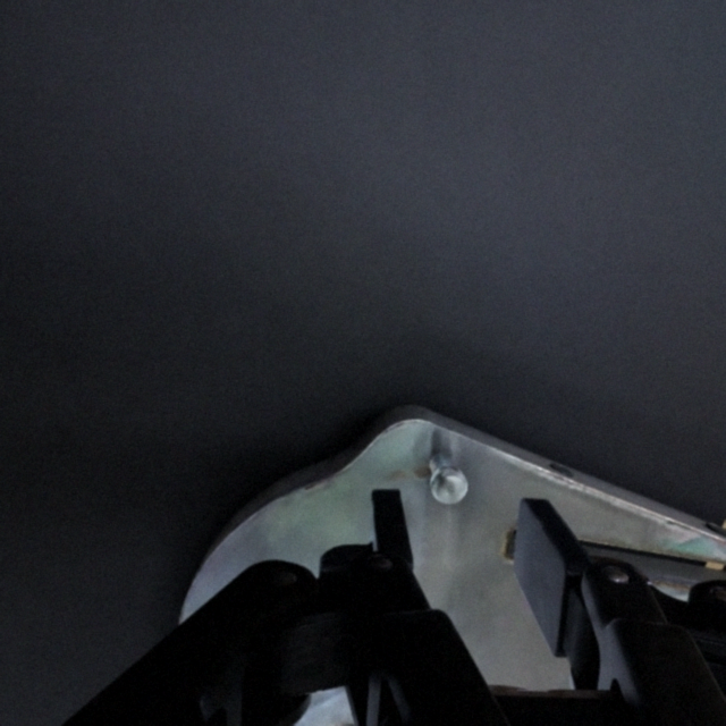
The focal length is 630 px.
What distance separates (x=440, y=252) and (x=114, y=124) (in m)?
0.12

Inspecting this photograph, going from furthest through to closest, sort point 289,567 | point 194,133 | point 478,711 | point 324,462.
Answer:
1. point 324,462
2. point 194,133
3. point 289,567
4. point 478,711

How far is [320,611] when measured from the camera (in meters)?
0.11

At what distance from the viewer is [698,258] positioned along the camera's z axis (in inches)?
9.12

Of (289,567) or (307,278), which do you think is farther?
(307,278)

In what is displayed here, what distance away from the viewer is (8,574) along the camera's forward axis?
250 millimetres

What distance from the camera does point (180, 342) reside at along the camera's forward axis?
234mm

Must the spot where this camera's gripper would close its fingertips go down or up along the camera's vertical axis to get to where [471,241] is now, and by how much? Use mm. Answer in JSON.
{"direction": "up", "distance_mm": 87}

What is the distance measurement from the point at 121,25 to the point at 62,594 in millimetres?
213

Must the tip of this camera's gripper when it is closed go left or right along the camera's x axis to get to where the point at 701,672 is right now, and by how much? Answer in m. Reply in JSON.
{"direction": "right", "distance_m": 0.023}

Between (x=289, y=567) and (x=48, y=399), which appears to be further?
(x=48, y=399)

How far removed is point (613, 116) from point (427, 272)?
3.31 inches

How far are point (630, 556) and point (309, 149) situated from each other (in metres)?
0.20

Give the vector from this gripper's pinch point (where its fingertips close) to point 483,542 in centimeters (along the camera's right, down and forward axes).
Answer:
(1.9, 2.2, 6.0)

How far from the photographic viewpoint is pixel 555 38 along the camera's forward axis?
0.710 feet

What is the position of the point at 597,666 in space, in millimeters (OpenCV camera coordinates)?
(45, 58, 122)

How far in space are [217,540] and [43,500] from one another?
0.229 ft

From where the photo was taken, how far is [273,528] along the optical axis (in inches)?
8.91

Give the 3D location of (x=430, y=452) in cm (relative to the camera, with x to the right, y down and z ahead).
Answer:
(2.4, 3.1, 22.2)

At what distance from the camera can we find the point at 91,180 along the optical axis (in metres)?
0.22

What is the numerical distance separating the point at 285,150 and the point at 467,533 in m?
0.15

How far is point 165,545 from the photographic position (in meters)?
0.25

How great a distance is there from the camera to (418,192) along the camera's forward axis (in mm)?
225

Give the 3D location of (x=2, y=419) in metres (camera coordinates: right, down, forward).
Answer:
(-0.135, 0.021, 0.238)

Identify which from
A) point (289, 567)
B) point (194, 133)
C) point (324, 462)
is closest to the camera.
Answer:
point (289, 567)

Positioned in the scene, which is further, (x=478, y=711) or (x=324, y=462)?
(x=324, y=462)

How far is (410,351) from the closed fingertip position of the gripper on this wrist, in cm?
8.3
